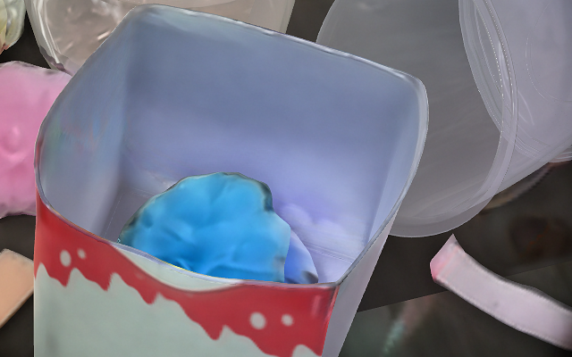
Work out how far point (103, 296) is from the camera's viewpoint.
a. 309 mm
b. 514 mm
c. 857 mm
b
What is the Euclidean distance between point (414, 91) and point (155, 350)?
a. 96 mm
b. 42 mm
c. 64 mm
a
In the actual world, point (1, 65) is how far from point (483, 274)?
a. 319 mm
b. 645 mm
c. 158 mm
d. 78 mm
c
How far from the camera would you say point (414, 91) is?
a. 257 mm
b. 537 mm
b
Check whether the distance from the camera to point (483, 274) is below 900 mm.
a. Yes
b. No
a
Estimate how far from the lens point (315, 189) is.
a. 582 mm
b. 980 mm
a
